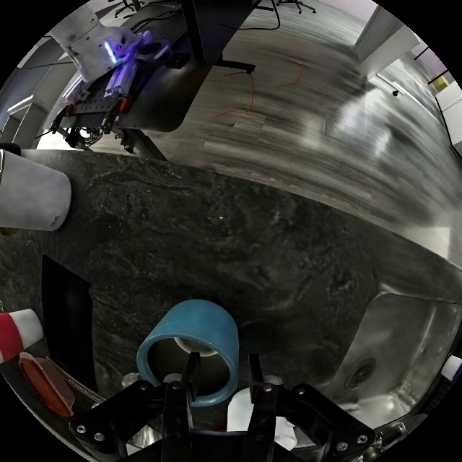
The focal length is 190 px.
Estimate the distance from the fingertips to the point at [250, 187]. Tell me briefly.
My estimate: 17.2cm.

how much to nudge the hand left or right for the point at [133, 242]
Reply in plain English.
11.0cm to the left to line up with the point at [133, 242].

How far laterally do the gripper fingers have to travel to be aligned with the point at [55, 230]? Tell me briefly.
That's 27.2cm to the left.

